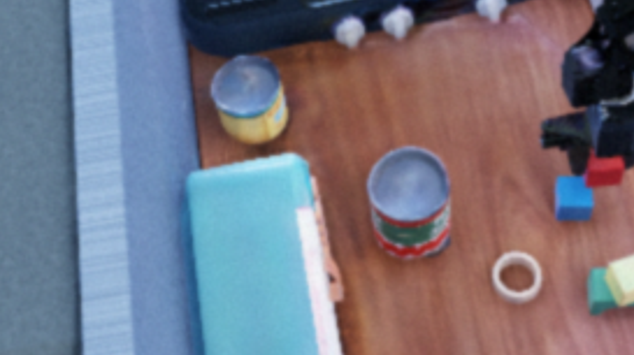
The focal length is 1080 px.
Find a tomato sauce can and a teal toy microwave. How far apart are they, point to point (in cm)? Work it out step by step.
Tomato sauce can: pixel (405, 189), depth ≈ 90.8 cm
Teal toy microwave: pixel (291, 337), depth ≈ 77.1 cm
Gap in the image plane ≈ 14.0 cm
Depth gap = 90.8 − 77.1 = 13.7 cm
Total distance = √(gap in the image plane² + depth gap²) = √(14.0² + 13.7²) = 19.6 cm
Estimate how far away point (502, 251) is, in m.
0.946
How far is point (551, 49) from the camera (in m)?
1.042
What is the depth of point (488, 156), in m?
0.993
